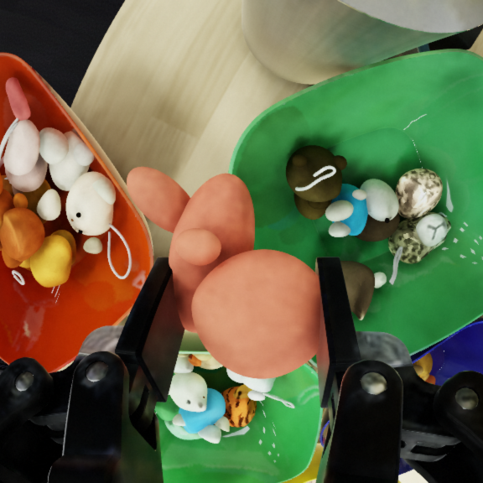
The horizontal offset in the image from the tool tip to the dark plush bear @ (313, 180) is 31 mm to the right.
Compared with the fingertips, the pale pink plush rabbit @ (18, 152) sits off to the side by 166 mm to the left.
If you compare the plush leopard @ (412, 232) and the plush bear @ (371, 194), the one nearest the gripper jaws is the plush bear.
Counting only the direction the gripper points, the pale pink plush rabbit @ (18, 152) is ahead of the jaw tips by 90 mm.
